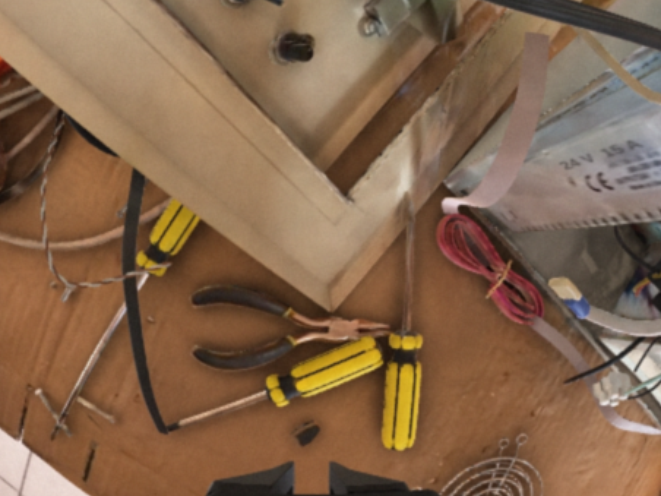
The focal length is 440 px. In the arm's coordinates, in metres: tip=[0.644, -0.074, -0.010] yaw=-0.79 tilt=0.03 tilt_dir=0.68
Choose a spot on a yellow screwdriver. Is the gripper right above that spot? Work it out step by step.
Yellow screwdriver: pixel (345, 362)
Where the gripper would land: (312, 425)
Offset right in the image: about 0.019 m
Offset up in the image: about 0.045 m
Image right, in the arm's axes = (cos(yaw), sin(yaw)) = (cos(-0.79), sin(-0.79)) = (0.704, -0.710)
Image up, in the arm's axes = (-sin(yaw), cos(yaw)) = (0.710, 0.704)
Move = offset right * image right + offset up * image up = 0.019 * (0.704, -0.710) + 0.045 * (0.710, 0.704) = (0.045, 0.018) m
New position = tip + move = (0.644, -0.074) + (0.045, 0.018) = (0.689, -0.056) m
Distance to move = sqrt(0.045^2 + 0.018^2) = 0.048 m
Lined up (within 0.02 m)? 0.048 >= 0.02, so no
